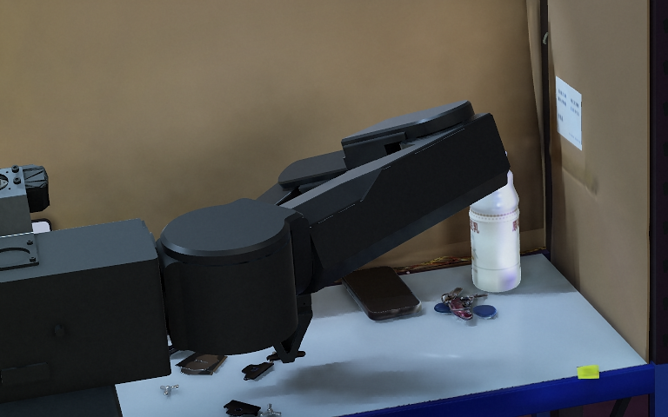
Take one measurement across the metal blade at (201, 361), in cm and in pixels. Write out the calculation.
Actual size ≈ 5.0 cm
Edge pixels: (180, 361), (218, 361)
Size in the image = 218 - 180 = 38 px
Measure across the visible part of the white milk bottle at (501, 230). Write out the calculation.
Actual size ≈ 6.6 cm
Edge pixels: (470, 231), (519, 230)
Size in the image = √((519 - 470)² + (231 - 230)²) = 49 px
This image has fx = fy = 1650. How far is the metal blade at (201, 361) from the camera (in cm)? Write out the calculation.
Distance = focal length · actual size / size in the image = 1650 · 5.0 / 38 = 217.1 cm
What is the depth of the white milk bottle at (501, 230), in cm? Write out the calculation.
Distance = focal length · actual size / size in the image = 1650 · 6.6 / 49 = 222.2 cm
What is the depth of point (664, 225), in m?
1.977
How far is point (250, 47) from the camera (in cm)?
222.4
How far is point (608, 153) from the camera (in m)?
2.092
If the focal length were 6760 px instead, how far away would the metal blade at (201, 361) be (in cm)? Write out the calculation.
Distance = focal length · actual size / size in the image = 6760 · 5.0 / 38 = 889.5 cm
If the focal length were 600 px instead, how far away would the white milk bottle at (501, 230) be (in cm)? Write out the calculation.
Distance = focal length · actual size / size in the image = 600 · 6.6 / 49 = 80.8 cm
